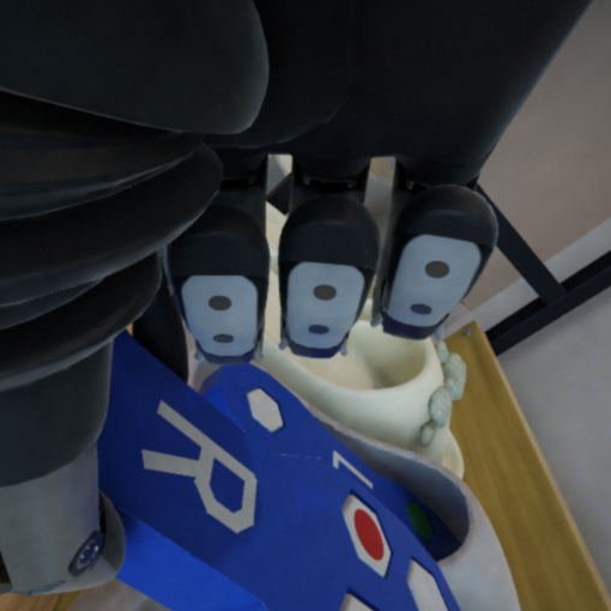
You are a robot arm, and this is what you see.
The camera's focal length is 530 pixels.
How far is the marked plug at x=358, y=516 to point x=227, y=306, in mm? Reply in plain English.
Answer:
Taking depth into account, the marked plug at x=358, y=516 and point x=227, y=306 are 107 mm apart.
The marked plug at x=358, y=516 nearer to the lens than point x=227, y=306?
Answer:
no
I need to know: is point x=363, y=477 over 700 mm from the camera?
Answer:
no
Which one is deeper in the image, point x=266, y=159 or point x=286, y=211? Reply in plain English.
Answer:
Of point x=286, y=211 and point x=266, y=159, the more distant from the viewpoint is point x=286, y=211.
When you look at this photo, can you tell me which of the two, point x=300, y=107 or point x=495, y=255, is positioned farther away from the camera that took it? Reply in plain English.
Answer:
Comparing point x=495, y=255 and point x=300, y=107, the more distant object is point x=495, y=255.
